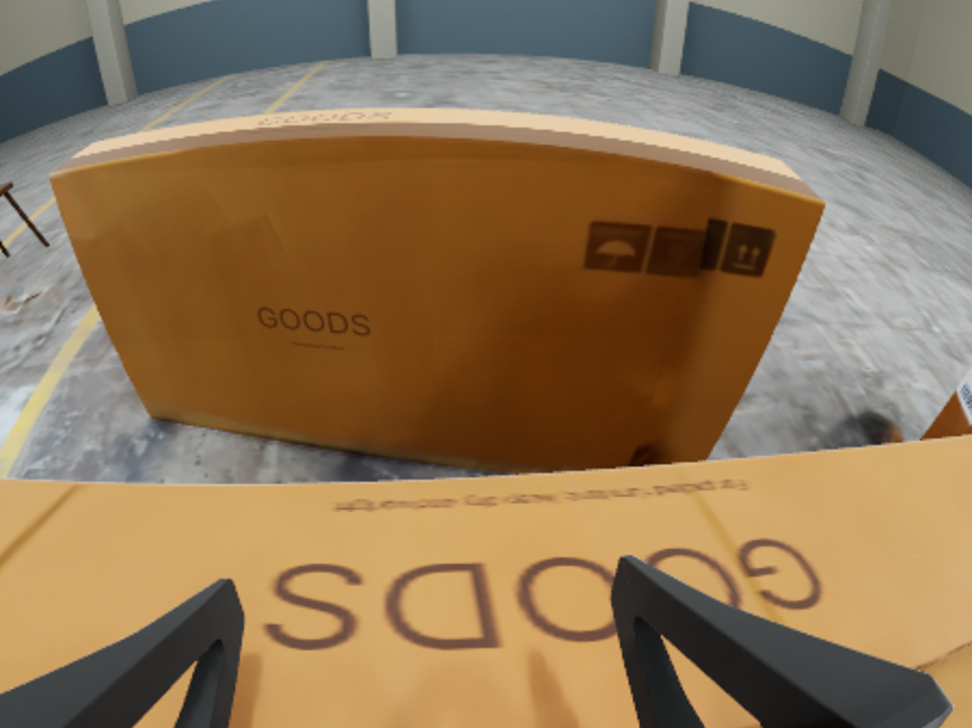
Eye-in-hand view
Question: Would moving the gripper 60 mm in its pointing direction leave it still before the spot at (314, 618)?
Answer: No.

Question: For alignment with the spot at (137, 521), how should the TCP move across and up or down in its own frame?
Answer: Move the gripper 139 mm left and 54 mm down.

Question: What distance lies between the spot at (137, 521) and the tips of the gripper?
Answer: Approximately 177 mm.

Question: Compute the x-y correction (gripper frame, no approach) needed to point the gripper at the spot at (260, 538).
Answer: Go 71 mm left and 52 mm down.

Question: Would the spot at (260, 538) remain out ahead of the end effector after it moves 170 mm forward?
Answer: No.

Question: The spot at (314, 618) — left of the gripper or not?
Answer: Yes.

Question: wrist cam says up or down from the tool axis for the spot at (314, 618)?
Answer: Go down.

